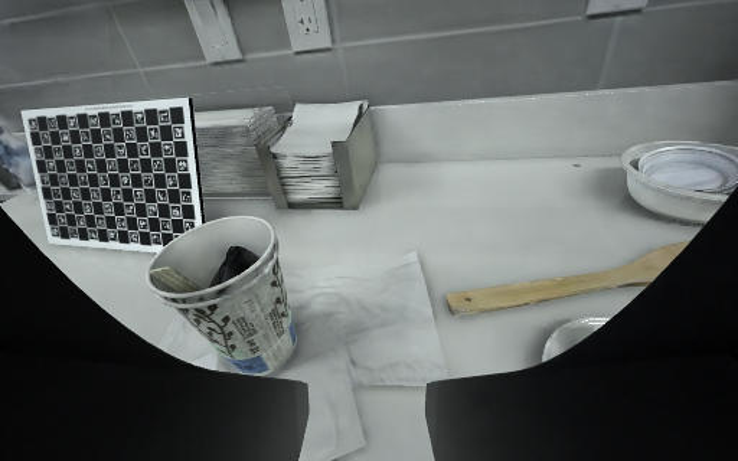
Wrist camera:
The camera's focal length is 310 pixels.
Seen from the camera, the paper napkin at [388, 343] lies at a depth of 288 mm.
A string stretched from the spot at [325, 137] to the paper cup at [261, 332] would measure 338 mm.
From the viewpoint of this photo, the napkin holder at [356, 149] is 469 mm away.
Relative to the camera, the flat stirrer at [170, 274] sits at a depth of 177 mm.
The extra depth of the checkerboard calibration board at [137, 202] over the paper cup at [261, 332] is 200 mm.
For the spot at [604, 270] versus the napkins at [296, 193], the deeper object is the napkins at [296, 193].
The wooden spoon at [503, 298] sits 303 mm from the camera.
